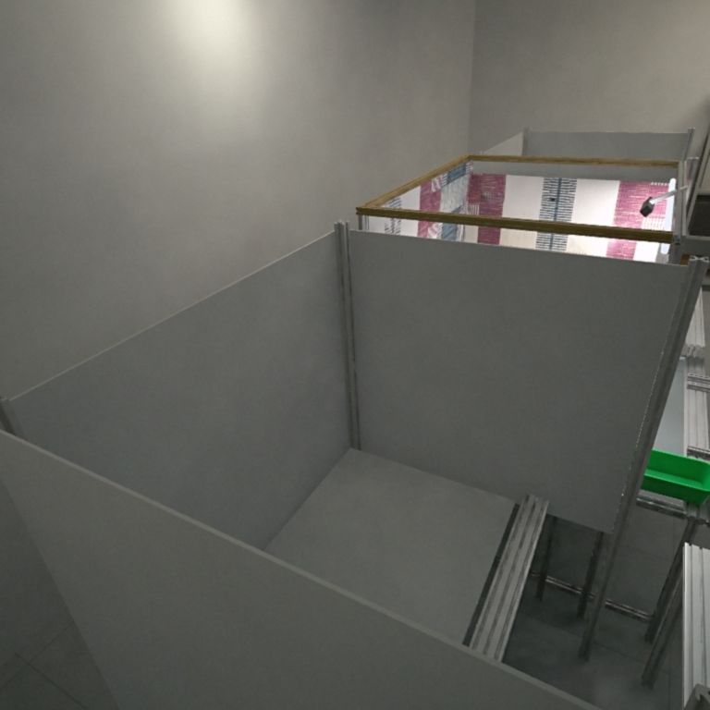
Say which is more distant from the camera: the point at <577, 231> or the point at <702, 275>. Answer: the point at <577, 231>
Say which is more distant from the camera: the point at <373, 205> or the point at <516, 220>. Answer: the point at <373, 205>
Is the point at <337, 254> less than 400cm out from the lens? True or false? Answer: true
camera to the point at <520, 523> distance pls
I need it in cm. Answer: about 181cm
